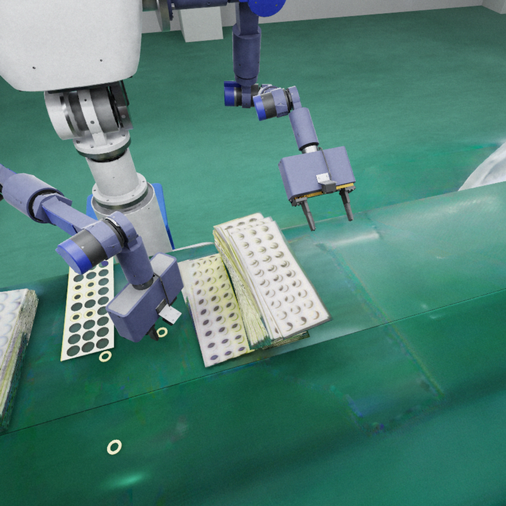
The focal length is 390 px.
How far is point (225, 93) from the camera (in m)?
1.14
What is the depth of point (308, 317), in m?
0.73
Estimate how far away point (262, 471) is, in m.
0.66
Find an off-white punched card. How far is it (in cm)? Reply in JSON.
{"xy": [205, 285], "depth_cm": 92.7}
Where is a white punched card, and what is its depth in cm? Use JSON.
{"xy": [269, 253], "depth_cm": 83.9}
